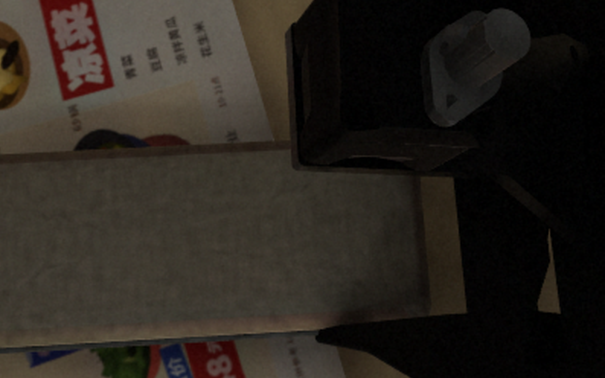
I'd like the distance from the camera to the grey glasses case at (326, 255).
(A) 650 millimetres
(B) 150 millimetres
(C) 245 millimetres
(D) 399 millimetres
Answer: C
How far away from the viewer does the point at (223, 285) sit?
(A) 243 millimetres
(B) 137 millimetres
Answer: A
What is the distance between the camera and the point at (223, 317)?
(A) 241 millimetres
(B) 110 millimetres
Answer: A
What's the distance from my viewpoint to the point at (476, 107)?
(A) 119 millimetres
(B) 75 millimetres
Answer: A
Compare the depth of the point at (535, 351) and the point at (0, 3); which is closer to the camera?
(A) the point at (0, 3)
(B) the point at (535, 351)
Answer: B
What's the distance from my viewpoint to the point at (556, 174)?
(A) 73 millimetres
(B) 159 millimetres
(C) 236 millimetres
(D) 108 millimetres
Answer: B
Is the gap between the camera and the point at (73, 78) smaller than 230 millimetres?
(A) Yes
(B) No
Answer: B
